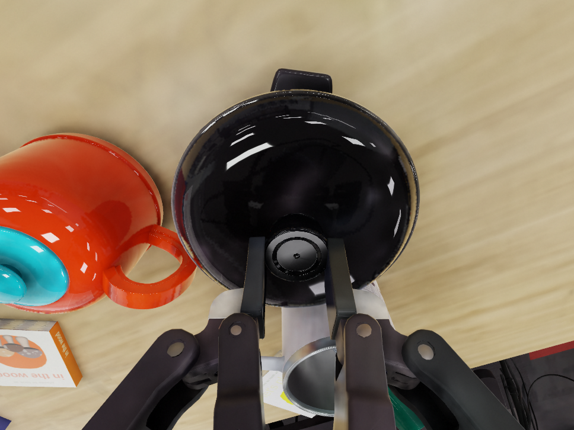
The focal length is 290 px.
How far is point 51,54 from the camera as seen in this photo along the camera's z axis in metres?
0.18

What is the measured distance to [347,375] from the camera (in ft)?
0.28

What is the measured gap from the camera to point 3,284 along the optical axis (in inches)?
5.80

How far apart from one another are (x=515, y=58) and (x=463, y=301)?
219 mm

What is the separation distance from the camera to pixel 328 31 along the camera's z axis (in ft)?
0.59

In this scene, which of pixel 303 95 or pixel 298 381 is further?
pixel 298 381

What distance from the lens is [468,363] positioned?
0.35 metres

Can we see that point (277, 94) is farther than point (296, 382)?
No

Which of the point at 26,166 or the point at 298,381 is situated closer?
the point at 26,166

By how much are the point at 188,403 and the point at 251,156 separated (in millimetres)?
93

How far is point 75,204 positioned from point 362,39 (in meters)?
0.19

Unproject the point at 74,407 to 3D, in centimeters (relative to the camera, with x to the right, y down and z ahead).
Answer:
(-28.6, 25.9, 38.9)

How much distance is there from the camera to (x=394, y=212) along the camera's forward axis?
0.14m

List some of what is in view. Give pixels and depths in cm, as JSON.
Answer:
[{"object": "white book", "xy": [29, 355], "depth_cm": 31.0}, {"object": "red teapot", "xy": [99, 231], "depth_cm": 16.6}]

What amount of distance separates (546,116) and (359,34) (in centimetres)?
14.5

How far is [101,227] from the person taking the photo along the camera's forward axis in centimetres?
16.6

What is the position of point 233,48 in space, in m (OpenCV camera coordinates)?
(-0.033, -0.103, 0.184)

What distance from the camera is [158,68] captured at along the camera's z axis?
0.618 ft
